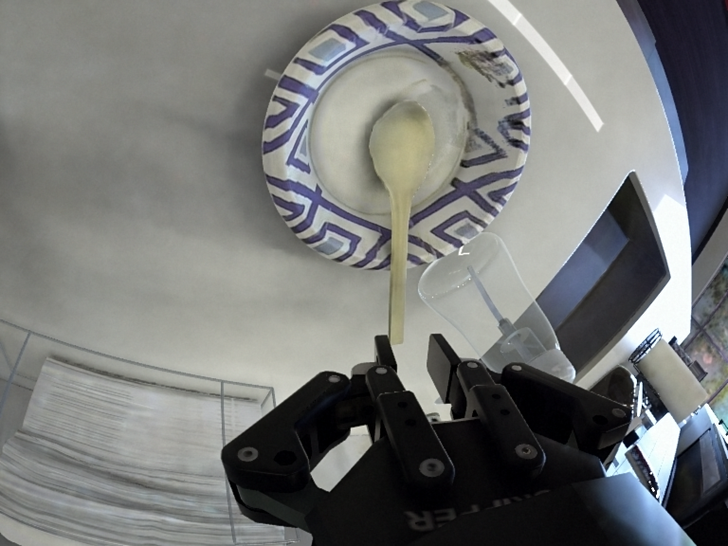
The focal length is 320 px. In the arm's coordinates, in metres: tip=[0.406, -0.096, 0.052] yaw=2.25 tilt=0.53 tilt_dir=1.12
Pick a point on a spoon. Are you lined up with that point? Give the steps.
Spoon: pixel (405, 123)
Where the gripper would land: (364, 259)
Error right in the image ≈ 0.019 m
Error up in the image ≈ 0.099 m
Image right, in the arm's axes = (cos(yaw), sin(yaw)) = (cos(2.25), sin(2.25)) = (-0.628, 0.778)
Image up, in the arm's axes = (-sin(yaw), cos(yaw)) = (-0.778, -0.628)
Move = error right × image right + error up × image up = 0.019 × (-0.628, 0.778) + 0.099 × (-0.778, -0.628) = (-0.089, -0.047) m
Goal = tip + move = (0.406, -0.096) + (-0.089, -0.047) = (0.317, -0.143) m
Distance to move = √((-0.089)² + (-0.047)²) = 0.101 m
Lined up (within 0.02 m)? 0.101 ≥ 0.02, so no
